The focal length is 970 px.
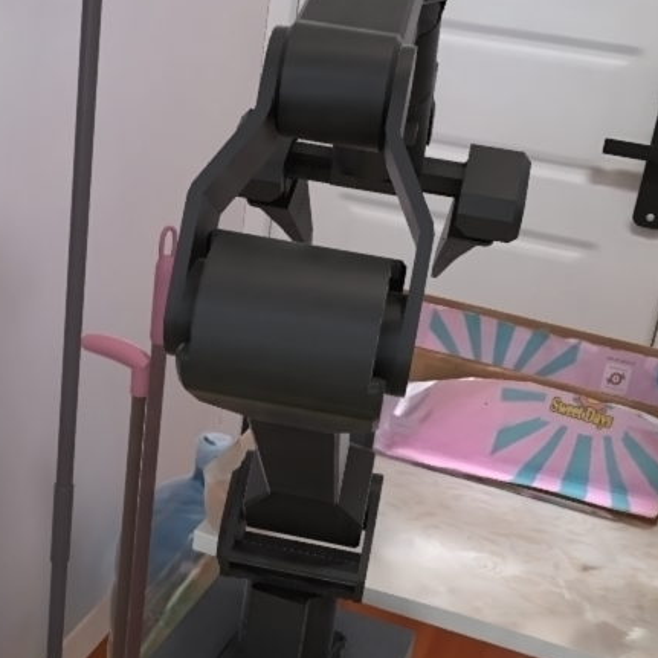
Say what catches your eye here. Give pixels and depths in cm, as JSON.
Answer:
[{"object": "pink cardboard box", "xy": [548, 405], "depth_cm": 82.2}, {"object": "dark clothes rail", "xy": [83, 130], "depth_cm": 86.7}]

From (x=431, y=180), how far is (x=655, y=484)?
0.373 meters

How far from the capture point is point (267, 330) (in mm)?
305

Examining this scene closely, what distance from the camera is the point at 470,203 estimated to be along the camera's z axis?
580mm

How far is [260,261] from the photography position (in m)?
0.312

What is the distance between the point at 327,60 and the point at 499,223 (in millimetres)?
282

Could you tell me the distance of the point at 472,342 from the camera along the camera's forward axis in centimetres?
100.8

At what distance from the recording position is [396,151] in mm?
318

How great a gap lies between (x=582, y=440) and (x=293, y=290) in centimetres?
57.2

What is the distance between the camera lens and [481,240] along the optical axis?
1.964 ft

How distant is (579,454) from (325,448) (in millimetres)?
473

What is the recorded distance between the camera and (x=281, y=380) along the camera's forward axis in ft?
1.017

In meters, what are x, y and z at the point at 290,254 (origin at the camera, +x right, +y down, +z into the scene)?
(-0.012, -0.024, 0.316)

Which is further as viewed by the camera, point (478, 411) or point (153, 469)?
point (153, 469)

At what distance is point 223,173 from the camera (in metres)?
0.325

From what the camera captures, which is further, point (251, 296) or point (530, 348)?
point (530, 348)

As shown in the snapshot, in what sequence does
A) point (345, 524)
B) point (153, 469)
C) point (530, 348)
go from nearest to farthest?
point (345, 524), point (530, 348), point (153, 469)

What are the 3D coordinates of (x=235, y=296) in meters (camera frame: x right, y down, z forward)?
(-0.029, -0.010, 0.306)
